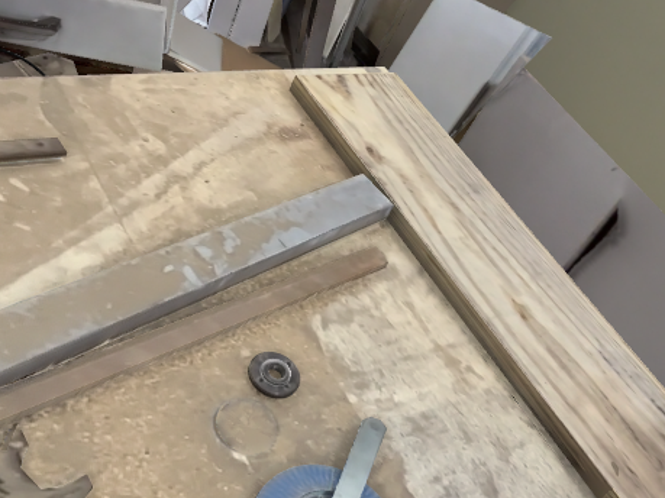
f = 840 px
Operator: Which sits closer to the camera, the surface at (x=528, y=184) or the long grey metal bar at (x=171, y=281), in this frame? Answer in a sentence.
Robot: The long grey metal bar at (x=171, y=281) is closer to the camera.
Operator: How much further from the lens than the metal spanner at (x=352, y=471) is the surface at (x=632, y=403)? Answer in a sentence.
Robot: I'd say 156 mm.
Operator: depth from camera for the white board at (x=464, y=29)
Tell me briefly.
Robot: Estimated at 2302 mm.
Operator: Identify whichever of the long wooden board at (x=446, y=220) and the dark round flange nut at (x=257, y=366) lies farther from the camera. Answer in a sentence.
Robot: My answer is the long wooden board.
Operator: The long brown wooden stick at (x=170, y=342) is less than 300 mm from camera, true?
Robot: nope
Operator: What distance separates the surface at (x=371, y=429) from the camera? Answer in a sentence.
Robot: Its depth is about 627 mm.
